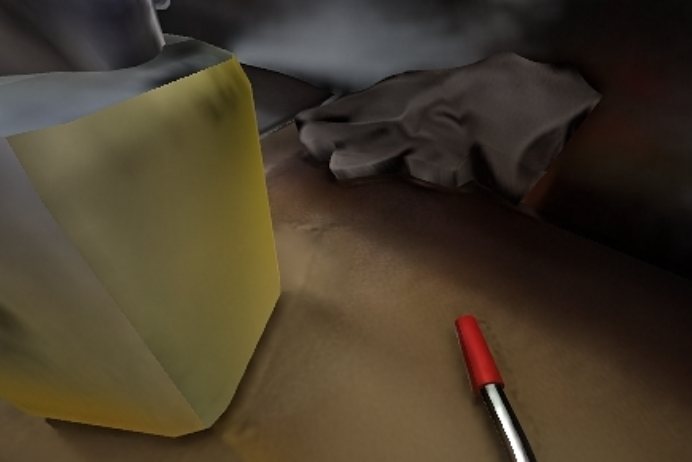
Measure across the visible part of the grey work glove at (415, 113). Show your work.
Physical size ≈ 14.3 cm
Edges: (332, 100), (570, 137)
Size in the image = √((570 − 332)² + (137 − 100)²) = 241 px
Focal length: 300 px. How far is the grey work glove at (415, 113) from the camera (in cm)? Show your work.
Distance from the camera = focal length × physical size ÷ size in the image = 300 × 14.3 ÷ 241 = 17.8 cm
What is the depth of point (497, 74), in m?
0.165
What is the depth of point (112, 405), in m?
0.061
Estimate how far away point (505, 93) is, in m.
0.166
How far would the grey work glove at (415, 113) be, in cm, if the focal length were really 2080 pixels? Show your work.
Distance from the camera = focal length × physical size ÷ size in the image = 2080 × 14.3 ÷ 241 = 123.4 cm
